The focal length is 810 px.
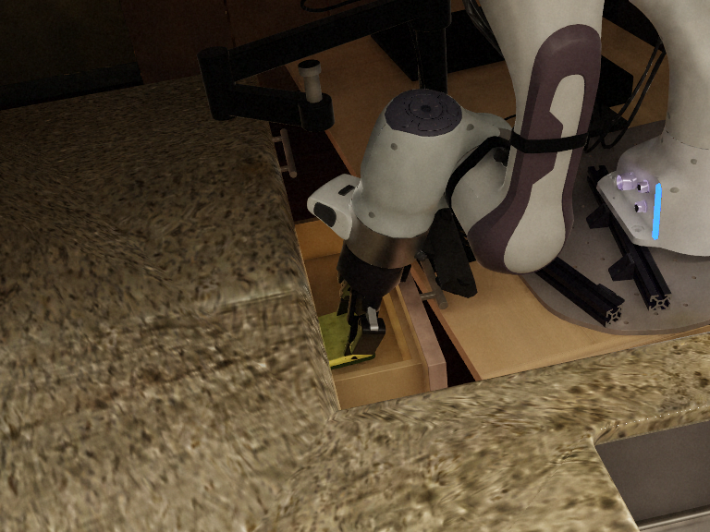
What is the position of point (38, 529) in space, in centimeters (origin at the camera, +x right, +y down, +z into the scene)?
(-27.0, 22.5, 68.8)

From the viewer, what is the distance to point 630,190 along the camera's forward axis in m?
1.079

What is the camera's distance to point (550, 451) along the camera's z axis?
691mm

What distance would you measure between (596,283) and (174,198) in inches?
22.65

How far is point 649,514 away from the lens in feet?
2.595

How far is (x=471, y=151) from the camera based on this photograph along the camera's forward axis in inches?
31.20

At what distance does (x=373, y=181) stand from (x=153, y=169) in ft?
1.704

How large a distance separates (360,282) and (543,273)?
11.23 inches

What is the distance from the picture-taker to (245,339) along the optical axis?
2.808ft

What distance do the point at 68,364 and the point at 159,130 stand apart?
541 mm

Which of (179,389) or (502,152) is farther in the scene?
(179,389)

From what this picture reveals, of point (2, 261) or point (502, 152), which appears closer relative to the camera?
point (502, 152)

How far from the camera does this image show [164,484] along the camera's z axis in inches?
28.01

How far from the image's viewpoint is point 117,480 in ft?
2.366

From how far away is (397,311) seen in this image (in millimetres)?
970

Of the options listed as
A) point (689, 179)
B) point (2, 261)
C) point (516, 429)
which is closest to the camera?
point (516, 429)

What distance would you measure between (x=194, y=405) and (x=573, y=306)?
48.3cm

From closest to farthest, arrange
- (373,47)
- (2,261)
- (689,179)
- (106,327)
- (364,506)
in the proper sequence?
1. (364,506)
2. (106,327)
3. (689,179)
4. (2,261)
5. (373,47)

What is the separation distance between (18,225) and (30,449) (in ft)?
1.433

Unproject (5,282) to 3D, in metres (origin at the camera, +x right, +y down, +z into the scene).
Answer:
(-0.432, 0.020, 0.997)

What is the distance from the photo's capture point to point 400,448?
0.712 metres

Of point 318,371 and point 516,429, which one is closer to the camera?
point 516,429

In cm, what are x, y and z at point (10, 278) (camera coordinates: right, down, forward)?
(-42.7, 1.5, 100.2)
